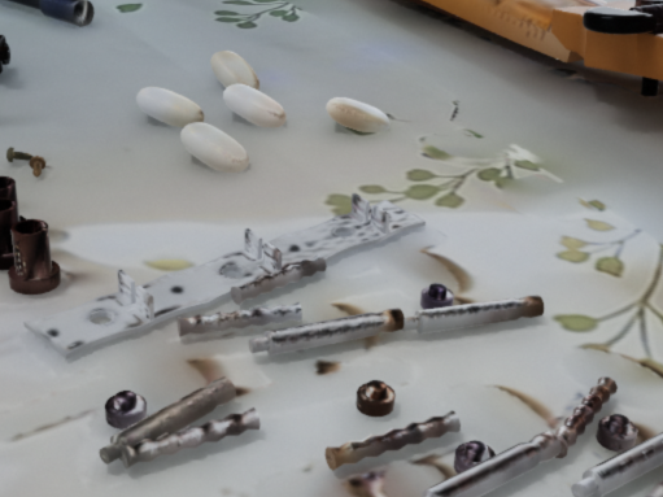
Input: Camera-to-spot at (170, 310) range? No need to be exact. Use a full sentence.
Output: From where the picture was taken, the spot at (170, 310) is about 23 centimeters away.
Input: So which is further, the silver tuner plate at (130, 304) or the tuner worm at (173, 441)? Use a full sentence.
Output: Comparing how far the silver tuner plate at (130, 304) and the tuner worm at (173, 441) are from the camera, the farther is the silver tuner plate.
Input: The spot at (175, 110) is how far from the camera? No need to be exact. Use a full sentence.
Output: Measured from the camera, the spot at (175, 110) is 32 centimeters away.
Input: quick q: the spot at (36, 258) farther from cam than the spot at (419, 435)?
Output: Yes.
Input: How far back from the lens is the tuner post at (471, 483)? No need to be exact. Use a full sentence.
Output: Relative to the camera, the tuner post at (471, 483) sits at a depth of 18 centimeters.
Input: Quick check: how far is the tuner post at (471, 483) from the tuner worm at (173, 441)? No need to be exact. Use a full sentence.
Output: Between the tuner post at (471, 483) and the tuner worm at (173, 441), the distance is 5 centimeters.
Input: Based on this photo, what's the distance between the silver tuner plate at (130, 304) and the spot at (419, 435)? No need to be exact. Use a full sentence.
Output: The distance separating the silver tuner plate at (130, 304) and the spot at (419, 435) is roughly 7 centimeters.
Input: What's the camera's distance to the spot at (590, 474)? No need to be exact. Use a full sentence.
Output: In camera coordinates, the spot at (590, 474) has a depth of 18 centimeters.
